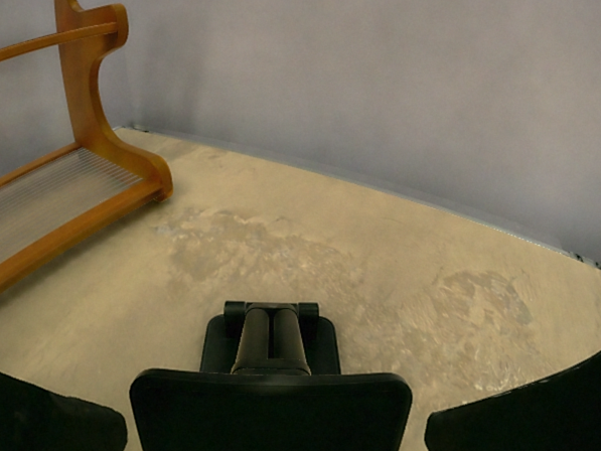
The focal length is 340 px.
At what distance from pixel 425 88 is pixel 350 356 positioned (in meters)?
0.275

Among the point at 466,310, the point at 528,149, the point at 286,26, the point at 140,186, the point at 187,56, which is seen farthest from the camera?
the point at 187,56

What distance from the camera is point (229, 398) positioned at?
6.6 centimetres

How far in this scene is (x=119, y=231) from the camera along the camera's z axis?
0.246 metres

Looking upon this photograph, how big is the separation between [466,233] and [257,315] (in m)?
0.218

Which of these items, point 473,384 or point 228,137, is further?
point 228,137

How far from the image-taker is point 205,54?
0.395 metres

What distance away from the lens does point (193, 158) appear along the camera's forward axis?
1.183 feet

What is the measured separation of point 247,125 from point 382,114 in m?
0.180

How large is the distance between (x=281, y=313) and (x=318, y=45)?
30.3cm

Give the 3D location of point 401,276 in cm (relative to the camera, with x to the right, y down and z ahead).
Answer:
(7.1, 3.6, 22.8)

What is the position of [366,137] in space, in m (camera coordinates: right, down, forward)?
(0.076, -0.101, 0.371)

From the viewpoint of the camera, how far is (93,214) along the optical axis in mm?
223

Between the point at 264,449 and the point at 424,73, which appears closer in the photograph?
the point at 264,449

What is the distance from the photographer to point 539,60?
24.3 centimetres

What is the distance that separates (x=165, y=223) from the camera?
0.848ft

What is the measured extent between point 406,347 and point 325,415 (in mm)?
127

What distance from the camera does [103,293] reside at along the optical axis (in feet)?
0.630

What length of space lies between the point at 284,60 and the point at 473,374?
36.1 cm

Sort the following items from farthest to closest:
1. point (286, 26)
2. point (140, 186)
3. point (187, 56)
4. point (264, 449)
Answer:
point (187, 56), point (286, 26), point (140, 186), point (264, 449)

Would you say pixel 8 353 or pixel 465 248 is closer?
pixel 8 353

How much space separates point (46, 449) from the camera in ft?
0.145

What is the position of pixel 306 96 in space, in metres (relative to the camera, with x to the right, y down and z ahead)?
(0.008, -0.152, 0.374)
